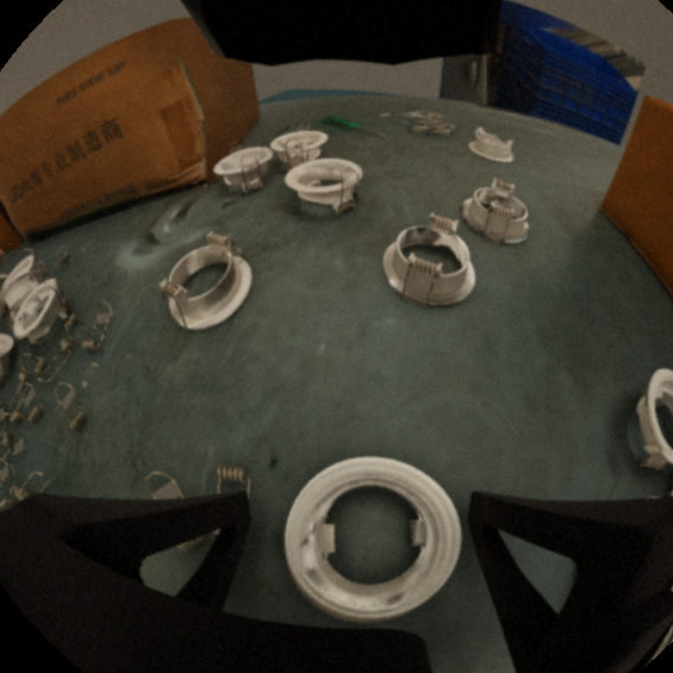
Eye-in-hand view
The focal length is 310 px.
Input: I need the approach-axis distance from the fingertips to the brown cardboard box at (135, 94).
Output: 6.7 centimeters
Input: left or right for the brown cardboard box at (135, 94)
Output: left
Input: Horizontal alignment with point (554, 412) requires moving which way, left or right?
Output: right
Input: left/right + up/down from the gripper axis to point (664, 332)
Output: right 25.2 centimeters, then up 6.2 centimeters
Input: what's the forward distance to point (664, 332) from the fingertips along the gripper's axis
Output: 6.9 centimeters
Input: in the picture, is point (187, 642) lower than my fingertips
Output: yes
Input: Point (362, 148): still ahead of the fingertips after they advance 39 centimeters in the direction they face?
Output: no
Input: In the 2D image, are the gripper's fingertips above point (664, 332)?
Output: no
